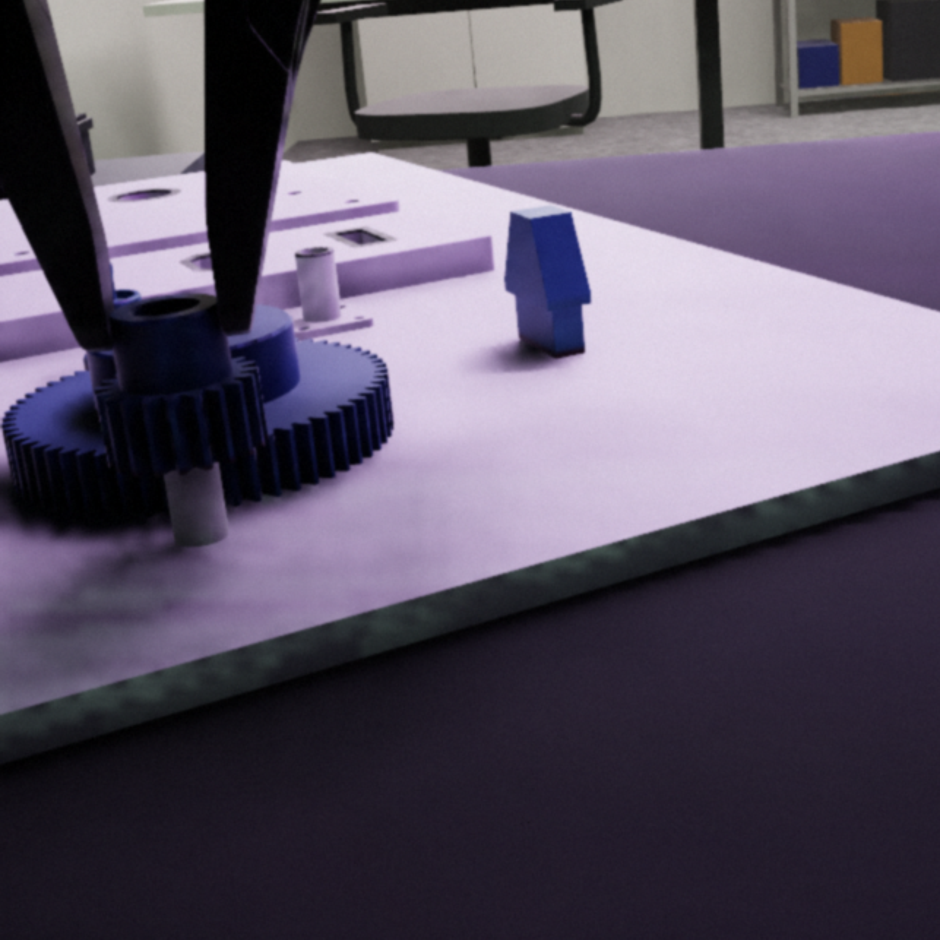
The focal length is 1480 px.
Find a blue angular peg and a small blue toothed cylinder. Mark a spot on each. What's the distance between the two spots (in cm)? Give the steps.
Blue angular peg: pixel (562, 293), depth ≈ 27.8 cm
Small blue toothed cylinder: pixel (186, 385), depth ≈ 19.7 cm
Difference across the image ≈ 5.3 cm
Depth difference = 27.8 - 19.7 = 8.1 cm
Distance = √(difference across the image² + depth difference²) = √(5.3² + 8.1²) = 9.7 cm
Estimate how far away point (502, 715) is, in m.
0.170
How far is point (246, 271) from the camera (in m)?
0.196
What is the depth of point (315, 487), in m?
0.226
